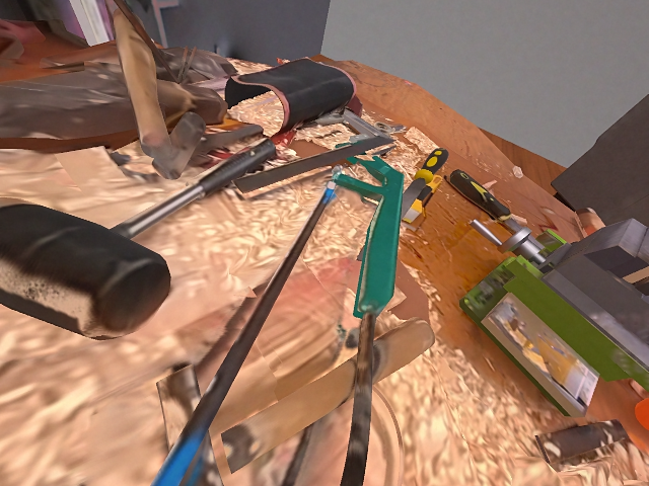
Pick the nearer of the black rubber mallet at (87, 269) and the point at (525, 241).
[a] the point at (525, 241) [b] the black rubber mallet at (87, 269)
b
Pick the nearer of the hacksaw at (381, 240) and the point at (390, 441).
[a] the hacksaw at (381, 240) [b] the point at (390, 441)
b
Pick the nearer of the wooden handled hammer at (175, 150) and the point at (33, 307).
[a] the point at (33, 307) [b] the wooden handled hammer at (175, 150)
a
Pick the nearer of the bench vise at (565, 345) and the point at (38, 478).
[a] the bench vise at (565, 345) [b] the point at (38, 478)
b
